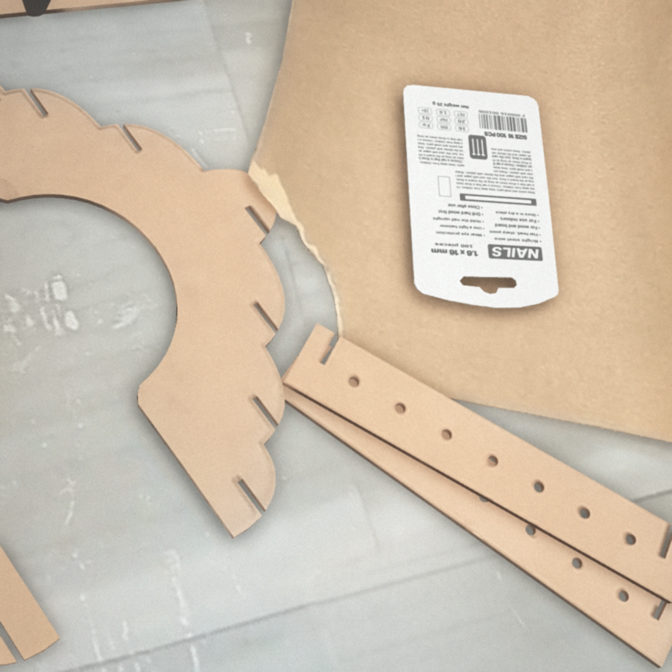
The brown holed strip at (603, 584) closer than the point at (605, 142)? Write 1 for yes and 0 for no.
1
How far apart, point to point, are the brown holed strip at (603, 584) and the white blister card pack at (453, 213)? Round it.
7 in
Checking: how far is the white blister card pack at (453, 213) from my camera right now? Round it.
22 in
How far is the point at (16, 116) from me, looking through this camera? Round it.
21 in
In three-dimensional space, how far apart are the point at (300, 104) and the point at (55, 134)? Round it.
5 in
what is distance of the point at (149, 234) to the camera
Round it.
20 in
